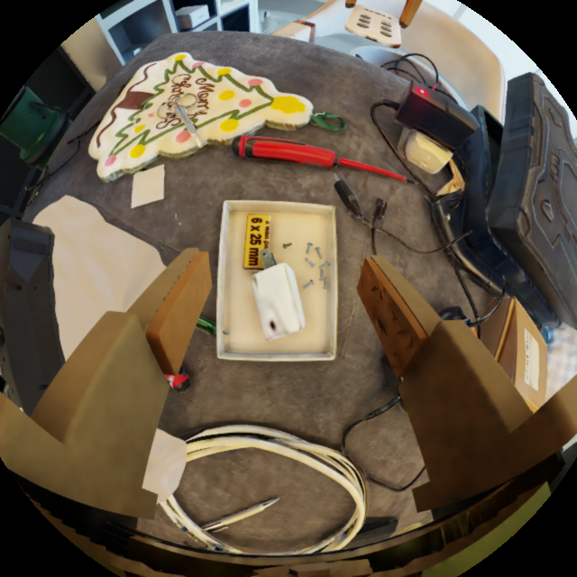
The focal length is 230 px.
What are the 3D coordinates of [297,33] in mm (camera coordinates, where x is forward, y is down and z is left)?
(272, -543, -20)

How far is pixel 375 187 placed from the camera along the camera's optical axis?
7.10 inches

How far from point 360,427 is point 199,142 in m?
0.277

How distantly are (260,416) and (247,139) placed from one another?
221 millimetres

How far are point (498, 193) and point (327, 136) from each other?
16.4cm

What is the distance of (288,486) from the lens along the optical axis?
0.159 meters

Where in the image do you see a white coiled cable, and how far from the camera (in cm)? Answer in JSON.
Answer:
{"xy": [319, 451], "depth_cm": 14.9}

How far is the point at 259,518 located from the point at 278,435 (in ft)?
0.428

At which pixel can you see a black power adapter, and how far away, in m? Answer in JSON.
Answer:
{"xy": [425, 107], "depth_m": 0.120}

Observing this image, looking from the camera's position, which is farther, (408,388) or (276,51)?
(276,51)

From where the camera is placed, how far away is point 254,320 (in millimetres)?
164

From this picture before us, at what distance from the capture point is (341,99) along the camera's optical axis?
18.5 centimetres

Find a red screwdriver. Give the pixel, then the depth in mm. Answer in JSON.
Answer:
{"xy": [323, 155], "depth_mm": 163}

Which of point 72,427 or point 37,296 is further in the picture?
point 37,296

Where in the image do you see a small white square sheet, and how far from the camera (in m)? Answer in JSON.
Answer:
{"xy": [142, 187], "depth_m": 0.161}

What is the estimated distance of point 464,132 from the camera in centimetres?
12.1

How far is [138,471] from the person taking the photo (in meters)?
0.024

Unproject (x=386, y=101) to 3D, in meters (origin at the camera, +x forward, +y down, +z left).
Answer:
(0.142, -0.164, -0.086)

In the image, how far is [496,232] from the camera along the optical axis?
5.34 inches

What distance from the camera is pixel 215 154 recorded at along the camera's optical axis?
17.0 centimetres
